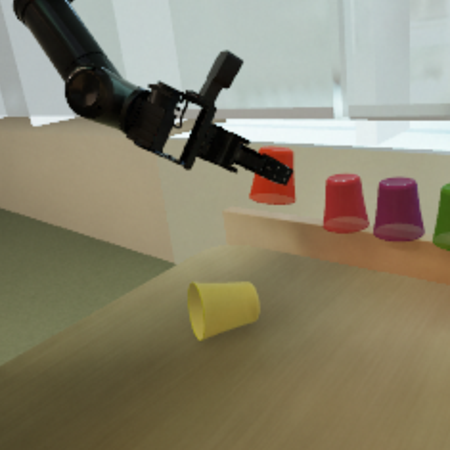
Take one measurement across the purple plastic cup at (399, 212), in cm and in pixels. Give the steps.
True size ≈ 9.9 cm
Opposite edges: (399, 176), (399, 240)
Size in pixels = 240 - 176 = 64 px
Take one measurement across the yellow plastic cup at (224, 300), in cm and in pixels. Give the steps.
True size ≈ 6.2 cm
Opposite edges: (224, 283), (224, 331)
Size in pixels = 331 - 283 = 48 px
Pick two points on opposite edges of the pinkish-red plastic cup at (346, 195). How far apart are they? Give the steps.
True size ≈ 9.4 cm
Opposite edges: (346, 174), (346, 233)
Size in pixels = 233 - 174 = 59 px
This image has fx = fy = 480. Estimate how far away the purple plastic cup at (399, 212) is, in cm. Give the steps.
Distance = focal length × true size / size in pixels = 480 × 9.9 / 64 = 74.2 cm
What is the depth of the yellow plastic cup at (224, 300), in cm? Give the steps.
Distance = focal length × true size / size in pixels = 480 × 6.2 / 48 = 62.0 cm
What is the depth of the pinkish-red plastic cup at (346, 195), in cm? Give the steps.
Distance = focal length × true size / size in pixels = 480 × 9.4 / 59 = 76.5 cm
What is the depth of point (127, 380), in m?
0.57
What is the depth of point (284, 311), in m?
0.68
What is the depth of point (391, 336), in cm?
59.5
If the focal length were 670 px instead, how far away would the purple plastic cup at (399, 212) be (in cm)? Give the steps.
Distance = focal length × true size / size in pixels = 670 × 9.9 / 64 = 103.6 cm
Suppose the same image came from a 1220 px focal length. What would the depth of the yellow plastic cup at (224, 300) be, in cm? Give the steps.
Distance = focal length × true size / size in pixels = 1220 × 6.2 / 48 = 157.6 cm
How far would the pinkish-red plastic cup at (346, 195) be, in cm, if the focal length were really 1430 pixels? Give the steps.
Distance = focal length × true size / size in pixels = 1430 × 9.4 / 59 = 227.8 cm
